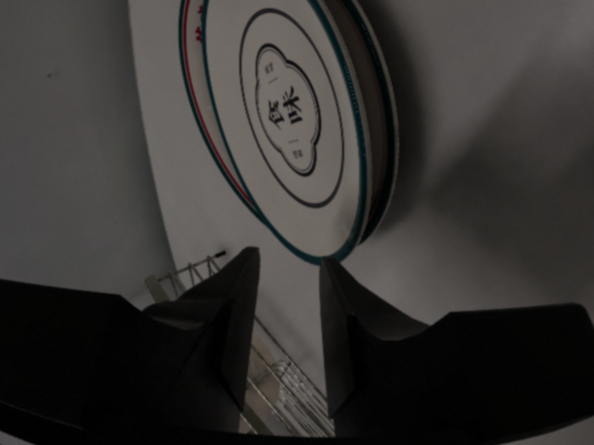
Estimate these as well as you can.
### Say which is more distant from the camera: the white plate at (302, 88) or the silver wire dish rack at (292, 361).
The silver wire dish rack.

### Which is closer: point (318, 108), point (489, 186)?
Point (489, 186).

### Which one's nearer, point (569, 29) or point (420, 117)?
Point (569, 29).

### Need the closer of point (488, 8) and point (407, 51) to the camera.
Point (488, 8).

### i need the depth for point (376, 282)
25.1 centimeters.

